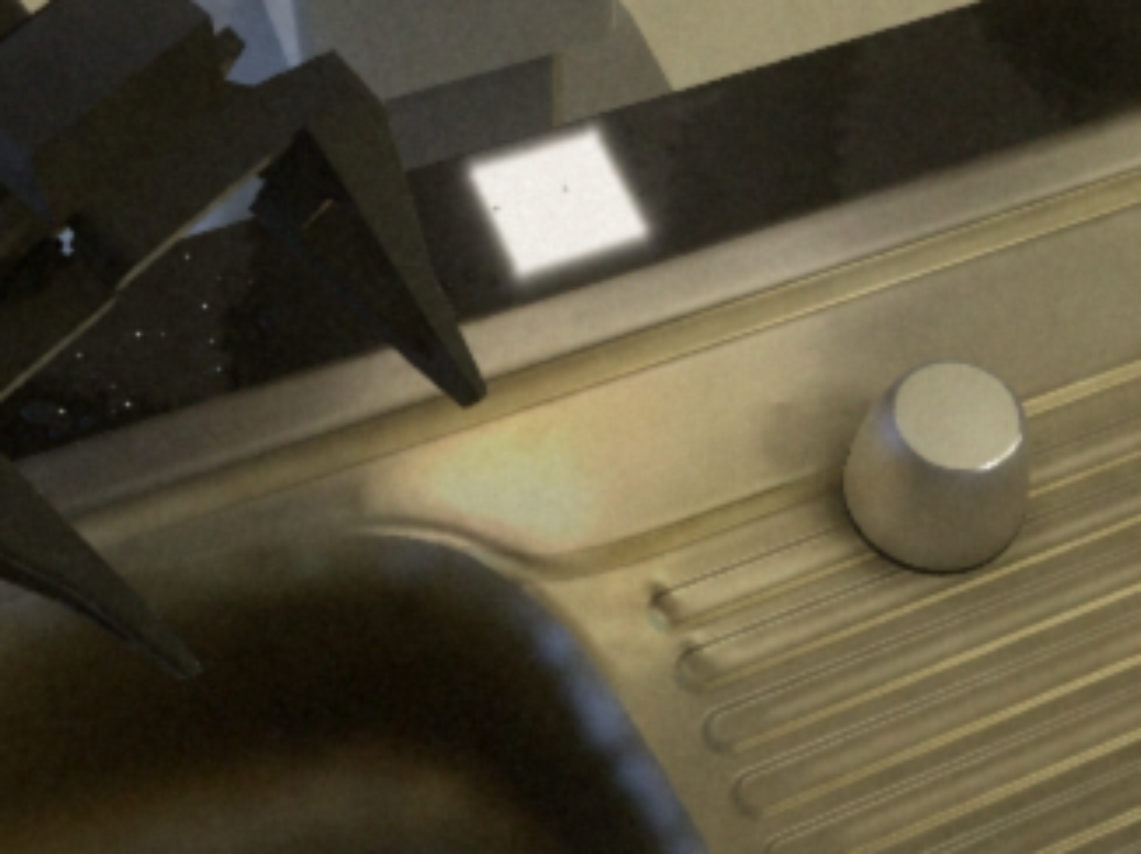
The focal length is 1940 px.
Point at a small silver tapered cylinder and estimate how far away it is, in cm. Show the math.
Location: (953, 442)
Edge pixels: (896, 566), (993, 371)
Size in pixels = √((993 − 896)² + (566 − 371)²) = 218 px
Real size ≈ 7.5 cm
Depth = focal length × real size / size in pixels = 1940 × 7.5 / 218 = 66.7 cm
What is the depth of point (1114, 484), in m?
0.694
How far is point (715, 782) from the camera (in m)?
0.621
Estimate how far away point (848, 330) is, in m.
0.723
